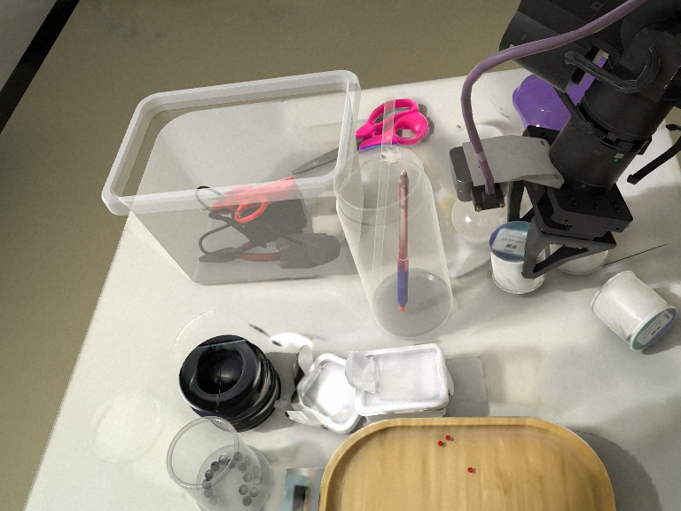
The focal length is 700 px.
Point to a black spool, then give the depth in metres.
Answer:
(225, 365), 0.621 metres

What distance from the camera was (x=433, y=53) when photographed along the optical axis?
7.013 ft

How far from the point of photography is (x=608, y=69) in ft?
1.597

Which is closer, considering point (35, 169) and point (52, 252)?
point (52, 252)

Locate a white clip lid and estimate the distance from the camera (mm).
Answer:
(314, 384), 631 mm

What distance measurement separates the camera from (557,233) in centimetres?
53.7

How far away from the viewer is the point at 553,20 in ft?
1.583

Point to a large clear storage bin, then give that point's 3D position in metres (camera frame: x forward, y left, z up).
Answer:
(283, 236), at (0.655, 0.054, 0.018)

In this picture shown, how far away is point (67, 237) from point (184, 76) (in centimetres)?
71.5

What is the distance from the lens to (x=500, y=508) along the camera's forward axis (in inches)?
19.72

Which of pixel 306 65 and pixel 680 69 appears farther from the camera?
pixel 306 65

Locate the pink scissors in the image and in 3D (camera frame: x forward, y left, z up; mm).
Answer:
(411, 119), at (813, -83, 159)

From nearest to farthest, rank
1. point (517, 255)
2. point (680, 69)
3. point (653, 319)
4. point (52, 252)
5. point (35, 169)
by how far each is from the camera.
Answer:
1. point (680, 69)
2. point (653, 319)
3. point (517, 255)
4. point (52, 252)
5. point (35, 169)

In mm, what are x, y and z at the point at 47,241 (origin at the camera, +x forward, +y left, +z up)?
(1990, 836, 39)

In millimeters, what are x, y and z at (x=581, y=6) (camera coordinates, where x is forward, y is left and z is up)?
(472, -163, 168)

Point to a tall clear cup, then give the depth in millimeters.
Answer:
(403, 274), 558 millimeters

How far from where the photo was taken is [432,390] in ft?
1.855

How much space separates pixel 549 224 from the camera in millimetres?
534

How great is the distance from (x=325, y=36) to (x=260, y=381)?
1.914 m

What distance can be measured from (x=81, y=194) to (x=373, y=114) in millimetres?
1500

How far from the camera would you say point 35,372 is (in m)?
1.699

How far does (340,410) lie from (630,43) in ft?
1.202
